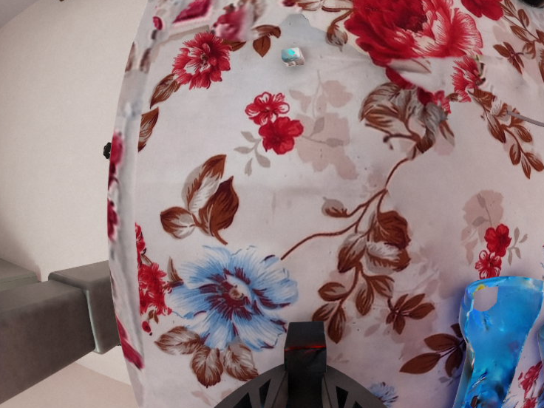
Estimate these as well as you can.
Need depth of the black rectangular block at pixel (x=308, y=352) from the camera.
The camera is 97 millimeters from the black rectangular block at pixel (x=308, y=352).
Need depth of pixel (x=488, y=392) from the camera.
The camera is 116 millimeters from pixel (x=488, y=392).
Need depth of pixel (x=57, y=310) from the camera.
The camera is 267 millimeters from pixel (x=57, y=310).
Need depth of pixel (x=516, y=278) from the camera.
The camera is 116 millimeters from pixel (x=516, y=278).
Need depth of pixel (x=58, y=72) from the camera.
The camera is 1141 millimeters from pixel (x=58, y=72).
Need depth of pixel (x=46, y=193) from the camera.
The camera is 1112 millimeters from pixel (x=46, y=193).
